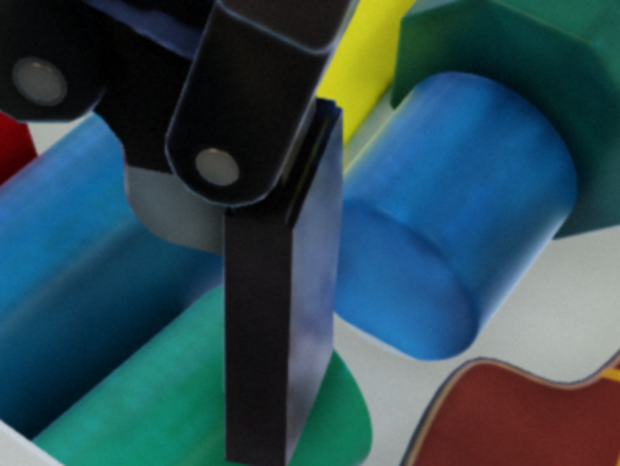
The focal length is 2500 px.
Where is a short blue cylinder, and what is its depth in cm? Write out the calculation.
Position in the image: (418, 267)
Endpoints: (356, 327), (526, 100)
Size in the image = √((526 − 356)² + (327 − 100)²) = 284 px
Actual size ≈ 3.8 cm
Distance = focal length × actual size / size in the image = 2500 × 3.8 / 284 = 33.5 cm
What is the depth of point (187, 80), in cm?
24.8
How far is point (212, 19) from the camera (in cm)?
24.1
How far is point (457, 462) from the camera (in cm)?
32.1
